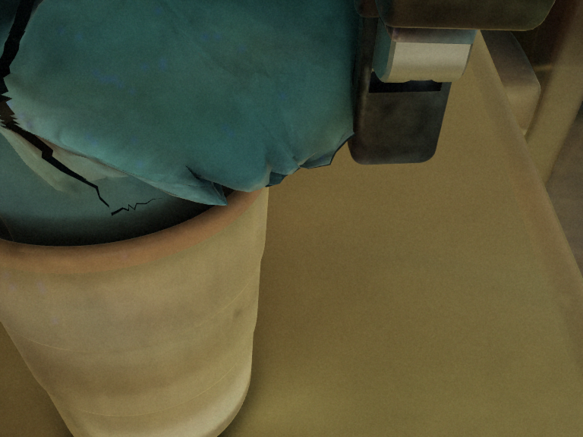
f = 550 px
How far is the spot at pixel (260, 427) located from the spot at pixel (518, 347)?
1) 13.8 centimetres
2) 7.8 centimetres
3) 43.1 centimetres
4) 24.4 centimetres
1
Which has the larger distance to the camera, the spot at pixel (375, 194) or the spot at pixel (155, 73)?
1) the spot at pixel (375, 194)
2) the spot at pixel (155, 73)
1
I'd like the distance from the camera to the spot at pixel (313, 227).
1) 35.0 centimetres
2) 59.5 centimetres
1
